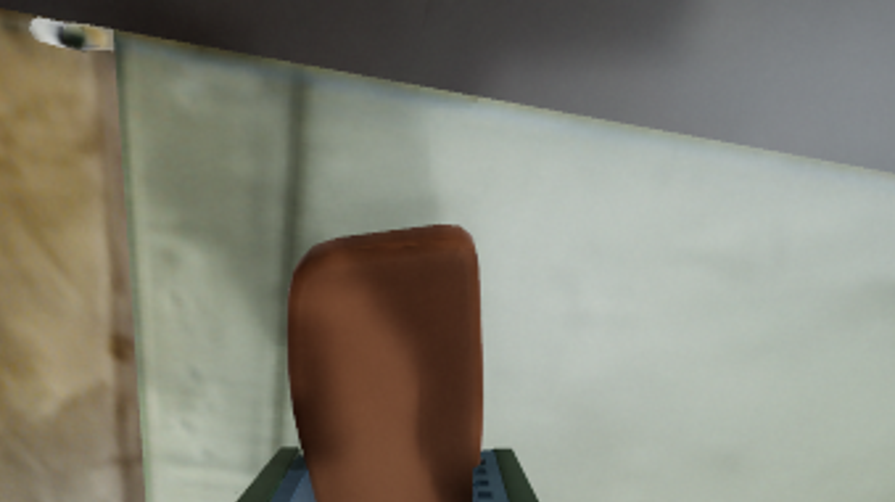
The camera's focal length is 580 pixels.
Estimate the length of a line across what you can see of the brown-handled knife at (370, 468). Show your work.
Actual span ≈ 2.6 cm
Endpoints: (306, 468), (471, 468)
Span in the image = 471 − 306 = 165 px
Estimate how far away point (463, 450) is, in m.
0.089
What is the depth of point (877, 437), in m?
0.153
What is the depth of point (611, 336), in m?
0.138
